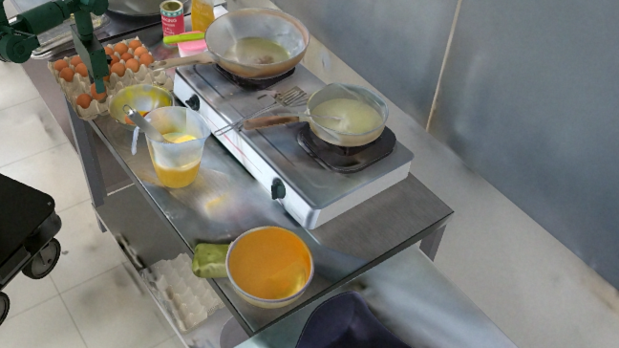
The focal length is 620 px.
Prompt: Which of the saucepan at 371,122 or point 125,46 is the shorter distance from the camera?
Response: The saucepan at 371,122.

Prompt: how far apart the saucepan at 371,122 and the red open tin can at 176,11
Measure in cm. A rough figure will do. Spell it out.
Response: Eighty-one centimetres.

Prompt: I want to know how far the wok at 284,46 is from the camera. Measure in cm. A rough figure will do. Spell it out.
Response: One hundred eighty-nine centimetres.

Prompt: What distance separates the clear plastic jug at 176,127 from the camera, in cm? A rough figure will do. Spell it out.
Response: One hundred sixty-five centimetres.

Prompt: Along the viewing direction, how far away is point 196,277, in cm? A rough figure will do. Spell it out.
Response: Two hundred twenty centimetres.

